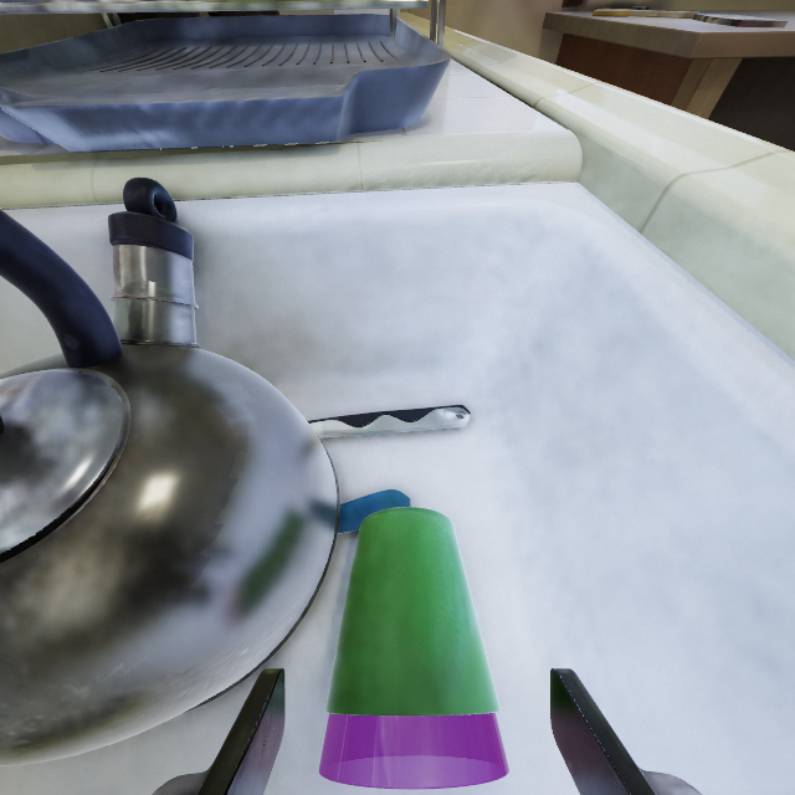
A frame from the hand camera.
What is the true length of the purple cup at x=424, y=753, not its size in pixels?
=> 69 mm.
